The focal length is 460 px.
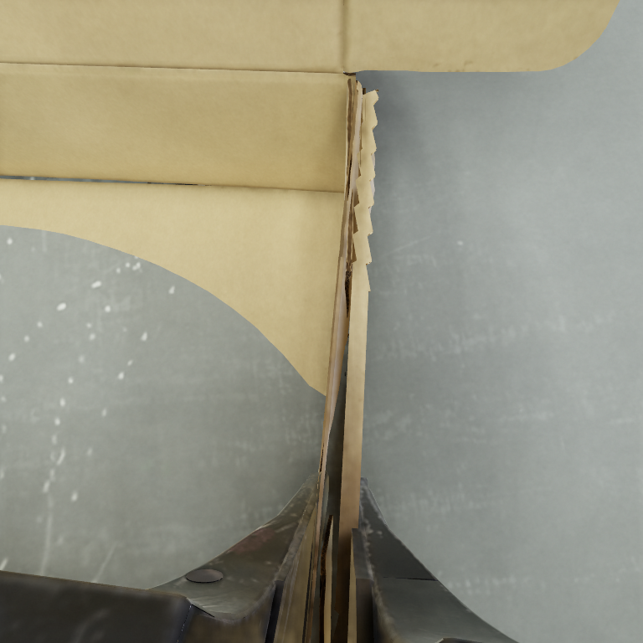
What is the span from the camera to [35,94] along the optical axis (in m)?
0.144

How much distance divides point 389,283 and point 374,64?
7.8 cm

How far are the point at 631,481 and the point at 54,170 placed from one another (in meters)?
0.247

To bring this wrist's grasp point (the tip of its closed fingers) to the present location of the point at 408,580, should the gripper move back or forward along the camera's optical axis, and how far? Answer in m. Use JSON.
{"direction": "back", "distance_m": 0.060}

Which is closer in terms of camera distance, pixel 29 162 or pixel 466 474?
pixel 466 474

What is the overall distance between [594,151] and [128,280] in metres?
0.194

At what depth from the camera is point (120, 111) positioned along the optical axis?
5.83 inches

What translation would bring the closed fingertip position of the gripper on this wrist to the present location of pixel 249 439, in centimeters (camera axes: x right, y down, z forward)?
(-3.2, -0.3, 2.9)

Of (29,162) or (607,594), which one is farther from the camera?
(29,162)

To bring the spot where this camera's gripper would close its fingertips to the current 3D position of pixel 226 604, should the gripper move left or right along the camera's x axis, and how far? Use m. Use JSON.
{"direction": "left", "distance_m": 0.017}

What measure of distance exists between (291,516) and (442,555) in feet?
0.263

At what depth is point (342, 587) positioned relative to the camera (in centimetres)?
9.8

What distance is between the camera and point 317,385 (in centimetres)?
17.0

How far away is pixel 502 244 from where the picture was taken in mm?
178

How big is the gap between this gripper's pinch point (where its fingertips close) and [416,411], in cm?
4.3

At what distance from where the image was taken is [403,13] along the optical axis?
0.350 ft

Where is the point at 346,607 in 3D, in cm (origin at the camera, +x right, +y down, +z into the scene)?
(0.5, 6.1, 9.7)

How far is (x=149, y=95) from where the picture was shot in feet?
0.458

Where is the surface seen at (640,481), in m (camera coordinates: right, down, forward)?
(0.110, 0.055, 0.158)

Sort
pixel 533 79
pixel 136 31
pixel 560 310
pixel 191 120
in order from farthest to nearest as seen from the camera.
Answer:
pixel 533 79, pixel 560 310, pixel 191 120, pixel 136 31

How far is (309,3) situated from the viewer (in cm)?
10.9

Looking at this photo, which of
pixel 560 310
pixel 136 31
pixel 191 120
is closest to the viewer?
pixel 136 31

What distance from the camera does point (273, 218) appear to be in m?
0.183

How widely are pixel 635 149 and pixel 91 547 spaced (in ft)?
0.842

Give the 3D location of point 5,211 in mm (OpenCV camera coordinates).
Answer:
(-133, -46, 192)

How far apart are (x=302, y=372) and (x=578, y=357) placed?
102mm

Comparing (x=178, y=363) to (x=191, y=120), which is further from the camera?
(x=178, y=363)
